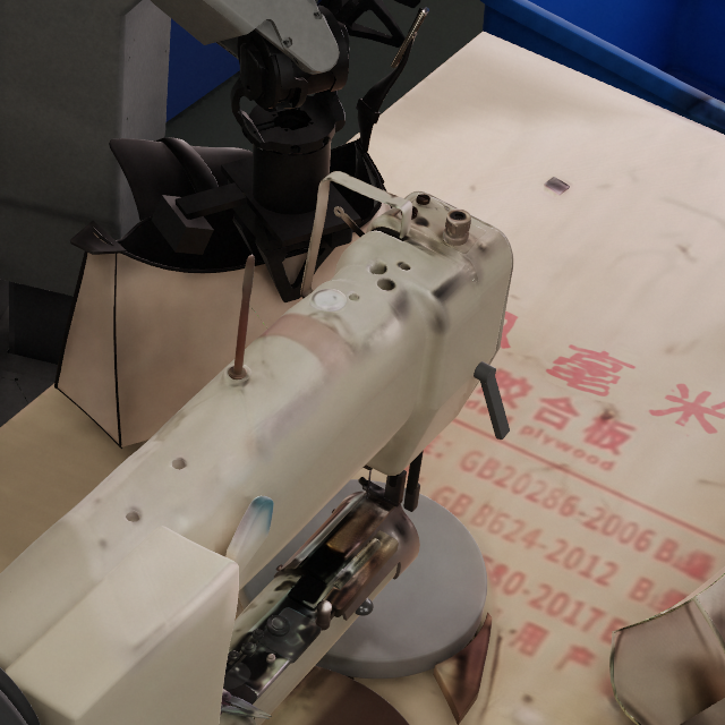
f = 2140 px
Is the brown leather offcut at (462,680) less than 2.1 meters out from the lens? Write 1 for yes and 0 for no.
Answer:
1
Check: the sewing machine at (378,354) nearer than 0.7 meters to camera? Write 1 for yes and 0 for no.
Answer:
0
What's the 3D distance the brown leather offcut at (462,680) to the sewing machine at (378,354) (m)?
Answer:
0.38
Would you say point (315,624) lies more than 1.8 meters from where the camera is? Write 1 for yes and 0 for no.
Answer:
0
I need to know: is point (5,692) over 0.6 meters from the camera? Write 1 for yes and 0 for no.
Answer:
1
How far is point (315,624) to point (5,692) (m)?
Answer:
0.39
Find the depth of point (278,230). (in m)
Answer:
1.56
i need the depth for point (258,585)
(in m)
Answer:
1.59
